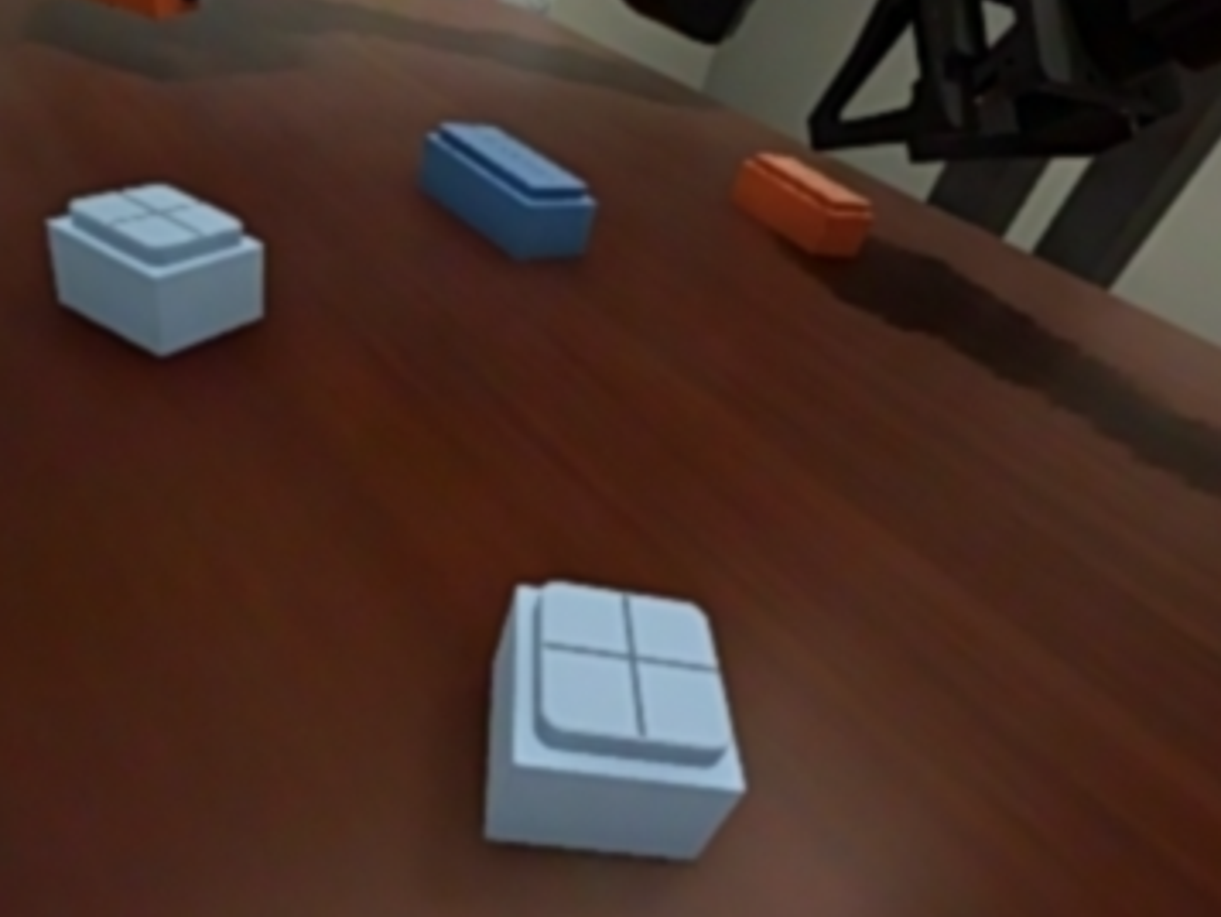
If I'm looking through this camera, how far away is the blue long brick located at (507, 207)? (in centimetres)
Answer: 27cm
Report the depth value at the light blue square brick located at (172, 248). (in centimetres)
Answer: 17cm
